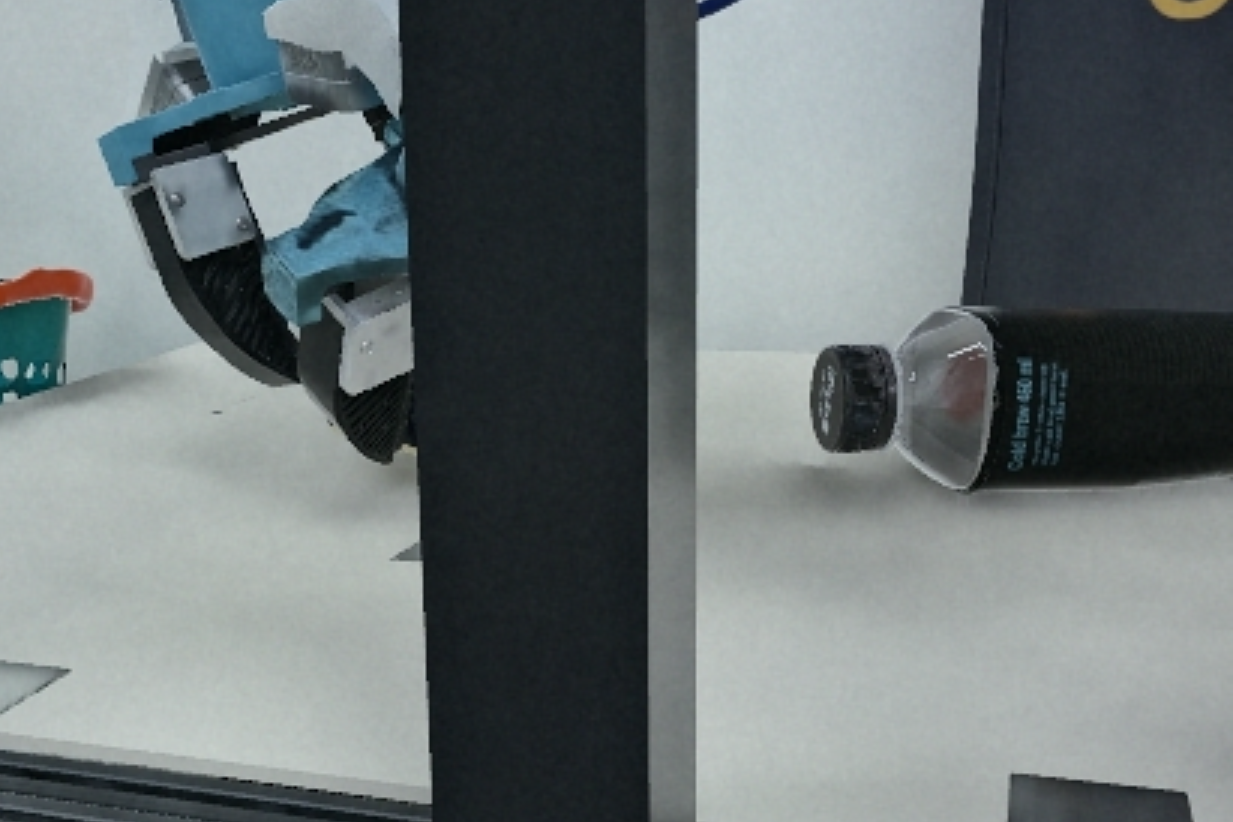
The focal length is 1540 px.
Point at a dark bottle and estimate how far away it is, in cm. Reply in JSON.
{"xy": [1141, 400], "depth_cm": 54.8}
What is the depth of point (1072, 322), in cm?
55.3
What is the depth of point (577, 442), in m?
0.262
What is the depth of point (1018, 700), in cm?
38.0
